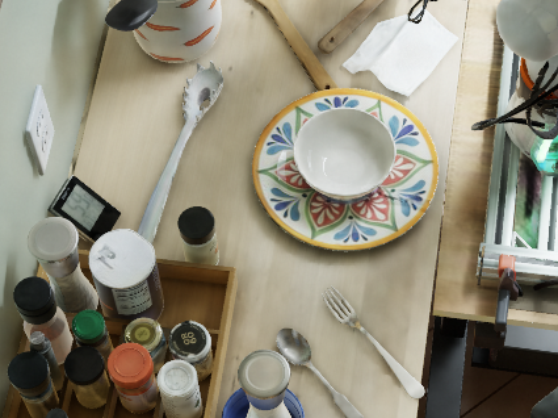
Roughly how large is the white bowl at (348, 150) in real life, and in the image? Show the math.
Actual span: about 14.6 cm
Edge pixels: (292, 153), (396, 153)
Span in the image = 396 - 292 = 104 px
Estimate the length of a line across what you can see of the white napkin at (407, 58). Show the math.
Actual span: about 11.3 cm
Edge pixels: (374, 29), (428, 76)
Span in the image = sqrt((428 - 374)^2 + (76 - 29)^2) = 72 px
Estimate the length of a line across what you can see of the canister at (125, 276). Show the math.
Actual span: about 8.2 cm
Edge pixels: (94, 283), (157, 270)
Span in the image = sqrt((157 - 94)^2 + (283 - 270)^2) = 64 px
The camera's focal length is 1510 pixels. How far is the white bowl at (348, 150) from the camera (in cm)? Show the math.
Depth = focal length * actual span / span in the image = 1510 * 14.6 / 104 = 212.0 cm
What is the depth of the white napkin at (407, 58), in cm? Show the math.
Depth = focal length * actual span / span in the image = 1510 * 11.3 / 72 = 237.0 cm
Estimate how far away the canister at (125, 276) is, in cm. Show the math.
Depth = focal length * actual span / span in the image = 1510 * 8.2 / 64 = 193.5 cm
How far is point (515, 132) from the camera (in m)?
2.21
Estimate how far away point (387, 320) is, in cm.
207.3
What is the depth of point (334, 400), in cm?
200.9
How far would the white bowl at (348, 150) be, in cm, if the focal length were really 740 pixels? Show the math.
Depth = focal length * actual span / span in the image = 740 * 14.6 / 104 = 103.9 cm
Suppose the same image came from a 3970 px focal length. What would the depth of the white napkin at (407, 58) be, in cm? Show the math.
Depth = focal length * actual span / span in the image = 3970 * 11.3 / 72 = 623.1 cm
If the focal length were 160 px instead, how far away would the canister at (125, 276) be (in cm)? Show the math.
Depth = focal length * actual span / span in the image = 160 * 8.2 / 64 = 20.5 cm
